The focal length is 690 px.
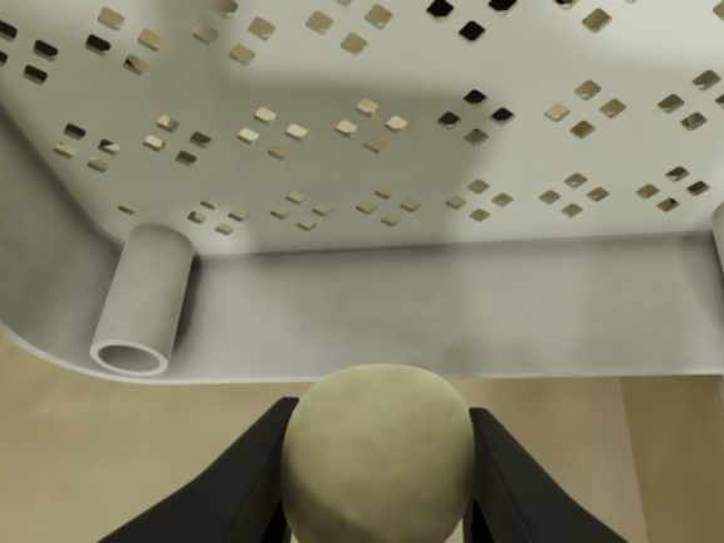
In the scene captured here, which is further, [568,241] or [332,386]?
[568,241]

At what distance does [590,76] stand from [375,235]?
2.79 inches

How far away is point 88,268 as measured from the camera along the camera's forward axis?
7.43 inches

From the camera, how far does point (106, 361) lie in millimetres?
179

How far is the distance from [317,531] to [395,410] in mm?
17

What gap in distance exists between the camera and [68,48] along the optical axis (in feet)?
0.462

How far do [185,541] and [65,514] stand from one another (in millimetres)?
258

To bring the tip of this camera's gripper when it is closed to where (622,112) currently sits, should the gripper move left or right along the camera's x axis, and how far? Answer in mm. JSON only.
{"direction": "right", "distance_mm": 52}

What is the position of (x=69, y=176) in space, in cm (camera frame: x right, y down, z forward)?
(-7.3, -2.4, 17.4)

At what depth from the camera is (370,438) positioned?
8.4cm

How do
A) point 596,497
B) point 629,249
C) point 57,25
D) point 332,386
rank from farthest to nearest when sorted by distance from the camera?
point 596,497 → point 629,249 → point 57,25 → point 332,386

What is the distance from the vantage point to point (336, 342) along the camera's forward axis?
7.12 inches

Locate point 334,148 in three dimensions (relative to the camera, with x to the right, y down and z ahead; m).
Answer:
(-0.006, -0.028, 0.160)

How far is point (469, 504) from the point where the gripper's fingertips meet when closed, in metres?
0.019

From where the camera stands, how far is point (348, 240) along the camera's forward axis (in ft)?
0.622

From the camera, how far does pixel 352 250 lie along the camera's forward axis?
7.60 inches

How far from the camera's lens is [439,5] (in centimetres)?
31.0

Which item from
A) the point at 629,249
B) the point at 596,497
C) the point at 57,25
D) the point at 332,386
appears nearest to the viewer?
the point at 332,386

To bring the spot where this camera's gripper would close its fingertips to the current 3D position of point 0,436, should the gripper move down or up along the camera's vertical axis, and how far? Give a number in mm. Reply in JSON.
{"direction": "down", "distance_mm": 48}

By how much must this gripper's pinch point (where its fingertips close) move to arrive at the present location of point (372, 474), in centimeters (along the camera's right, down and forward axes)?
(-0.2, -0.3, -3.4)

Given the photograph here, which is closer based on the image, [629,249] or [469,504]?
[469,504]

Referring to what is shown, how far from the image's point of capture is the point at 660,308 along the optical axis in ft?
0.559

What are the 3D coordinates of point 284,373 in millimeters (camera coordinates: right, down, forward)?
(-20, 27, 179)

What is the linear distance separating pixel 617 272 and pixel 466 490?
3.97 inches

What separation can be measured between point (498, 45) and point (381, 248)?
72 mm

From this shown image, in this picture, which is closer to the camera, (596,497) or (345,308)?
(345,308)

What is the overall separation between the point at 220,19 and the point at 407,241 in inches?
3.12
